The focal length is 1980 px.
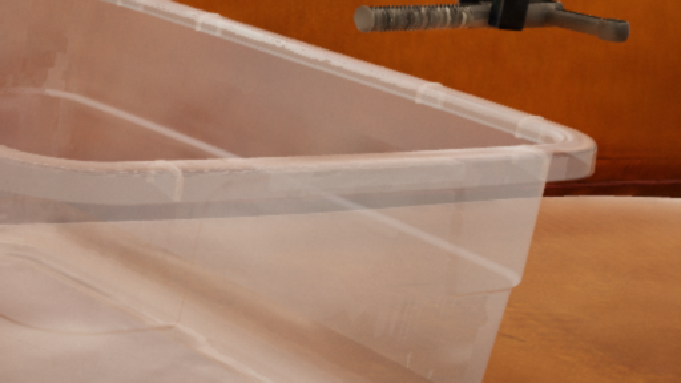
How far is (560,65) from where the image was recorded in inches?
52.37

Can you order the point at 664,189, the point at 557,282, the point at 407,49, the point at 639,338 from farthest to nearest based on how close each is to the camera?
the point at 664,189, the point at 407,49, the point at 557,282, the point at 639,338

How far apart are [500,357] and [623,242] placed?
0.290m

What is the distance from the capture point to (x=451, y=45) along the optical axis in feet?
4.181

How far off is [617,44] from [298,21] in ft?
0.866

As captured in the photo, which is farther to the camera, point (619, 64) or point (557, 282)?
point (619, 64)

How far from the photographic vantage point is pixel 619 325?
3.403 ft

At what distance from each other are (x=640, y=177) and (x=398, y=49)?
0.252 m

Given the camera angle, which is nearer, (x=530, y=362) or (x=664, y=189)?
(x=530, y=362)

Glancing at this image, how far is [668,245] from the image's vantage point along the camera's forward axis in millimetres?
1227

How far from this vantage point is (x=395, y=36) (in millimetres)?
1250

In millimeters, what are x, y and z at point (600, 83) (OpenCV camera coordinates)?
(178, -74, 1352)

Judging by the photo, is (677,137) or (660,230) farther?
(677,137)

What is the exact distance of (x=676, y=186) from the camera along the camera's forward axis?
1440mm

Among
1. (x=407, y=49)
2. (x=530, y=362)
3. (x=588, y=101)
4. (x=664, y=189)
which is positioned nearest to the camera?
(x=530, y=362)

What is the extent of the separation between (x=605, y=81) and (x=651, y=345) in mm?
380

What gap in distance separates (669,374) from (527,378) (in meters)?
0.081

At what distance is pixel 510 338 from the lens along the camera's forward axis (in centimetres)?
98.5

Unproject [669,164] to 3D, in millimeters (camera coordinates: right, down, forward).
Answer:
(235, -19, 1415)

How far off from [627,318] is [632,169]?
362mm

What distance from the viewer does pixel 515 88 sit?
130.8 centimetres

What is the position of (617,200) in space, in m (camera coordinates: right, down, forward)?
(0.191, 0.006, 1.364)

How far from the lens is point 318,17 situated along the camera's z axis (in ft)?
3.982
